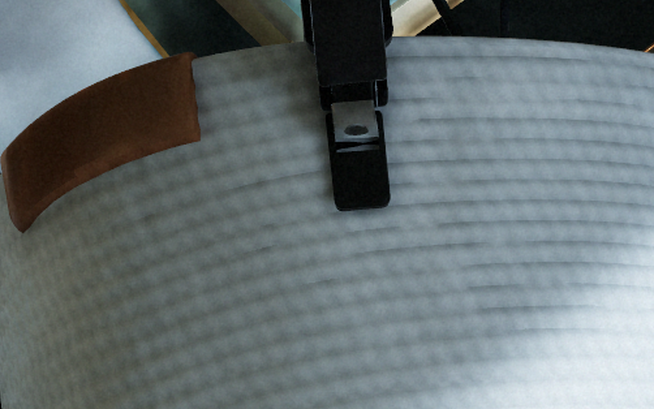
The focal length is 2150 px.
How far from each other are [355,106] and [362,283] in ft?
0.22

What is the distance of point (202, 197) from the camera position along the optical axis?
0.84m

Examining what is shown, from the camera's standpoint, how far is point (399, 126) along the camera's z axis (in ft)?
2.74

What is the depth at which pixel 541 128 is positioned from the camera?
33.30 inches

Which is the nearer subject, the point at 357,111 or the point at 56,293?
the point at 357,111

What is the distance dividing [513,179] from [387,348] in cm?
8.6

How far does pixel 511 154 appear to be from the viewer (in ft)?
2.75

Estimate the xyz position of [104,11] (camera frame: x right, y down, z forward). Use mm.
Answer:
(-156, -136, 1516)

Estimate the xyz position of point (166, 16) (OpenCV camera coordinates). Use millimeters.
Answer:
(-172, -202, 2310)

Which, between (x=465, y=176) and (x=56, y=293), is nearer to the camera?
(x=465, y=176)

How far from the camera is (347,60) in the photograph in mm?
809

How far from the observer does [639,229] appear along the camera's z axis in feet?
2.78

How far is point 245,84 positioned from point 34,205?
4.59 inches

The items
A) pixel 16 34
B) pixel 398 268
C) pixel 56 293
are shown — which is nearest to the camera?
pixel 398 268

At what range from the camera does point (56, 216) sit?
89.4cm

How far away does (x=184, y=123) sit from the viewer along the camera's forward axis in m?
0.85

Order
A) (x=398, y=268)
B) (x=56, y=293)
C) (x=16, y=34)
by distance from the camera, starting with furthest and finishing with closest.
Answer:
(x=16, y=34) → (x=56, y=293) → (x=398, y=268)

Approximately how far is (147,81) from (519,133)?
0.490 feet

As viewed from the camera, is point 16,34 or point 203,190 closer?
point 203,190

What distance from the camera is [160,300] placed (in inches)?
33.27

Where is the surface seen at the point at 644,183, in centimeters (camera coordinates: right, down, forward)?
(12.7, -0.9, 85.7)

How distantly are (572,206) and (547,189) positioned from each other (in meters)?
0.01

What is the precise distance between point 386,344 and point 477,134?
0.304ft
